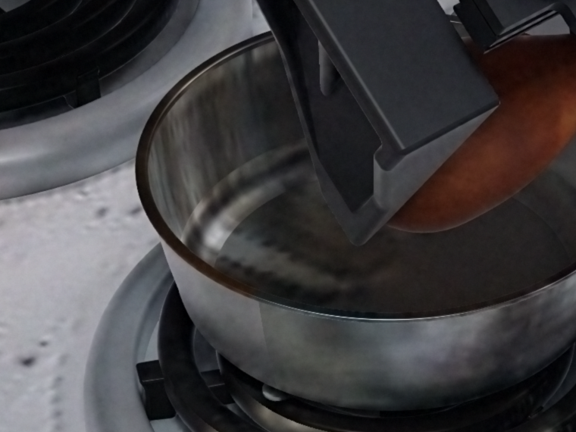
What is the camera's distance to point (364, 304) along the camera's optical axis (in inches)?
21.99

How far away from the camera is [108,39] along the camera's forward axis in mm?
637

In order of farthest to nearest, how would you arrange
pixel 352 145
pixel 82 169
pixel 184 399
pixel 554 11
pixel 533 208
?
pixel 82 169, pixel 533 208, pixel 184 399, pixel 352 145, pixel 554 11

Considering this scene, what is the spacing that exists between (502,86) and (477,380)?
0.179 feet

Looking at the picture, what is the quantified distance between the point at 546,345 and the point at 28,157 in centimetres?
14.3

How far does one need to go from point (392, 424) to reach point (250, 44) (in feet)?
0.293

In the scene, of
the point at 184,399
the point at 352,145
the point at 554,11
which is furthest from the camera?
the point at 184,399

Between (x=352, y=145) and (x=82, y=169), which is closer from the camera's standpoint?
(x=352, y=145)

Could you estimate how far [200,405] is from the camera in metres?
0.540

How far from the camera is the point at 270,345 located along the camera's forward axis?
1.721 ft

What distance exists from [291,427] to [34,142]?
116mm

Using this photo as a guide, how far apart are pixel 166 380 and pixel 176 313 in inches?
0.70

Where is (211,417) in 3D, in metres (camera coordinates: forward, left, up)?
(0.538, 0.014, -0.038)

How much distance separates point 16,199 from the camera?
62.4 centimetres

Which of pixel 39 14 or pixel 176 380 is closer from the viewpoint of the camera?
pixel 176 380

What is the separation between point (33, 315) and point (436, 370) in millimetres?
107

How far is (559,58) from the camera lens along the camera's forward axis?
20.97 inches

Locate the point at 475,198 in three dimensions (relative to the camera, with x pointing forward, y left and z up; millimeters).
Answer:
(519, -34, 3)

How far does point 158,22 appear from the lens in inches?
25.44

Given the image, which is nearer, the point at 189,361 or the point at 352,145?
the point at 352,145

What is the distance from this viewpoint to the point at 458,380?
1.723ft

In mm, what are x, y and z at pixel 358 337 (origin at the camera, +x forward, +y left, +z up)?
(514, -13, -22)

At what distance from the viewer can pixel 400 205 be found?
50.6 cm
